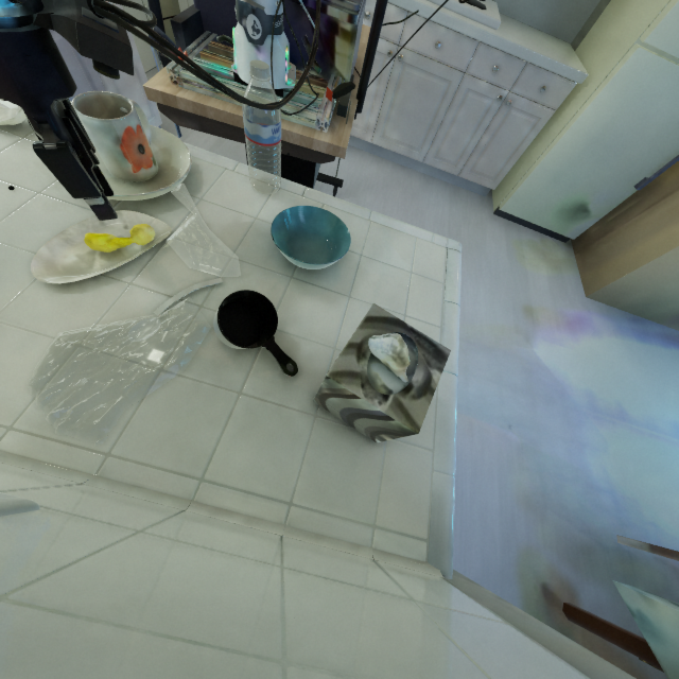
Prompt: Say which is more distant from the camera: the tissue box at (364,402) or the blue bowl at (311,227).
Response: In terms of distance to the camera, between the tissue box at (364,402) and the blue bowl at (311,227) the larger belongs to the blue bowl.

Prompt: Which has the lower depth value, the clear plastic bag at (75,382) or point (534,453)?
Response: In the depth comparison of the clear plastic bag at (75,382) and point (534,453), the closer one is the clear plastic bag at (75,382).

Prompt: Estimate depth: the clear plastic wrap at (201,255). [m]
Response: The distance from the camera to the clear plastic wrap at (201,255) is 0.44 m.

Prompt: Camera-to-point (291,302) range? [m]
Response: From the lens, point (291,302) is about 0.44 m away.

